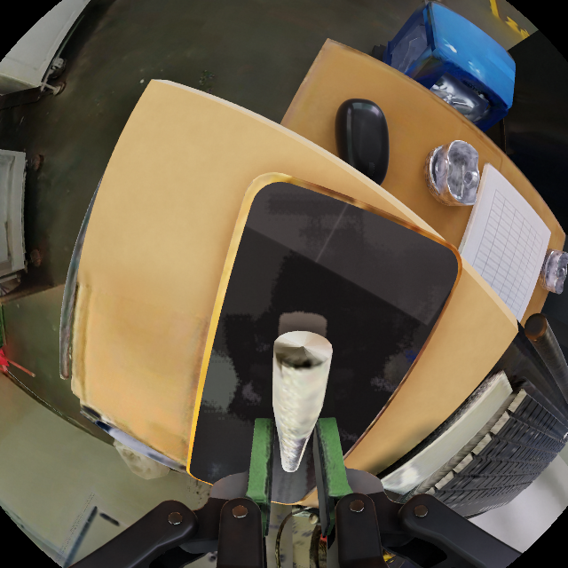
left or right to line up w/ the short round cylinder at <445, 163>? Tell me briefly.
right

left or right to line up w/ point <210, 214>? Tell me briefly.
left

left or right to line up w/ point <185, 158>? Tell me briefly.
left

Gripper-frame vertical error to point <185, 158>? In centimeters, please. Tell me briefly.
Shift 11.3 cm up.

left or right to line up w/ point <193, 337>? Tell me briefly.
left

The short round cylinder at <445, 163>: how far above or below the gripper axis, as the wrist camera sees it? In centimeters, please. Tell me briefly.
Roughly 16.4 cm up.

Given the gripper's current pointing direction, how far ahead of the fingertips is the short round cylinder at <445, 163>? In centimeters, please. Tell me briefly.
17.0 cm from the fingertips.

